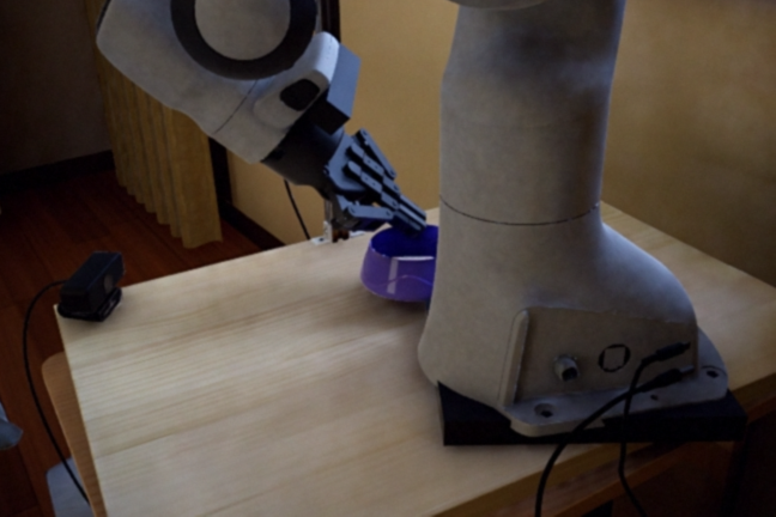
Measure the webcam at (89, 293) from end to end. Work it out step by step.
Real size ≈ 6.6 cm
Opposite edges: (88, 320), (92, 253)
Size in pixels = sqrt((92 - 88)^2 + (320 - 253)^2) = 67 px
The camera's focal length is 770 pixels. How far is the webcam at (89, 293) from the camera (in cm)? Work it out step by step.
Distance from the camera = focal length * real size / size in pixels = 770 * 6.6 / 67 = 75.9 cm
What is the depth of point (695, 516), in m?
1.129
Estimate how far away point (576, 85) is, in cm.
46.9
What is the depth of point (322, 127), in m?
0.628
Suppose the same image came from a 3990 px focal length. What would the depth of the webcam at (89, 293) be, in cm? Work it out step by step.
Distance from the camera = focal length * real size / size in pixels = 3990 * 6.6 / 67 = 393.0 cm
